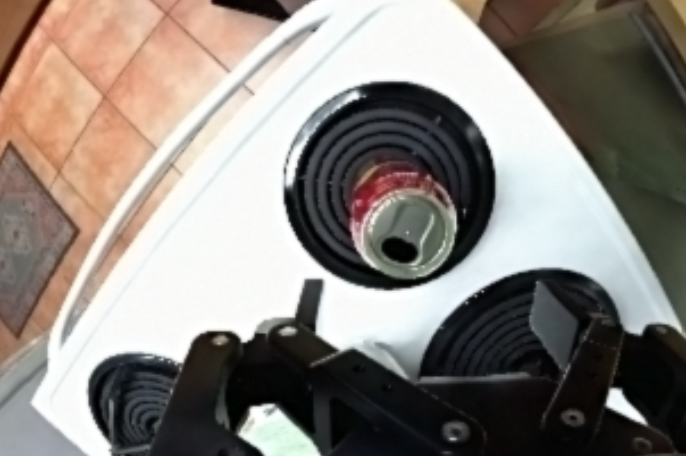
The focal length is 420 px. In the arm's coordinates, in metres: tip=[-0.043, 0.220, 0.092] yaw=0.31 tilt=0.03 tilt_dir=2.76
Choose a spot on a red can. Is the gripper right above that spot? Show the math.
Red can: pixel (400, 189)
Where the gripper would land: (409, 233)
Gap right in the image ≈ -0.006 m
Gap up in the image ≈ 0.026 m
Image right, in the arm's axes = (cos(yaw), sin(yaw)) = (cos(0.31), sin(0.31)) = (0.952, 0.305)
Image up, in the arm's axes = (-sin(yaw), cos(yaw)) = (-0.305, 0.952)
Move = gap right × image right + gap up × image up = -0.006 × (0.952, 0.305) + 0.026 × (-0.305, 0.952) = (-0.014, 0.023) m
New position = tip + move = (-0.043, 0.220) + (-0.014, 0.023) = (-0.057, 0.243) m
Distance to move = √((-0.014)² + 0.023²) = 0.027 m
Lined up (within 0.02 m)? 0.027 ≥ 0.02, so no
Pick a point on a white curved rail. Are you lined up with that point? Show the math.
White curved rail: pixel (278, 41)
Where the gripper would land: (409, 233)
Gap right in the image ≈ -0.116 m
Gap up in the image ≈ 0.141 m
Image right, in the arm's axes = (cos(yaw), sin(yaw)) = (cos(0.31), sin(0.31)) = (0.952, 0.305)
Image up, in the arm's axes = (-sin(yaw), cos(yaw)) = (-0.305, 0.952)
Move = gap right × image right + gap up × image up = -0.116 × (0.952, 0.305) + 0.141 × (-0.305, 0.952) = (-0.153, 0.099) m
New position = tip + move = (-0.043, 0.220) + (-0.153, 0.099) = (-0.196, 0.319) m
Distance to move = √((-0.153)² + 0.099²) = 0.182 m
Lined up (within 0.02 m)? 0.182 ≥ 0.02, so no
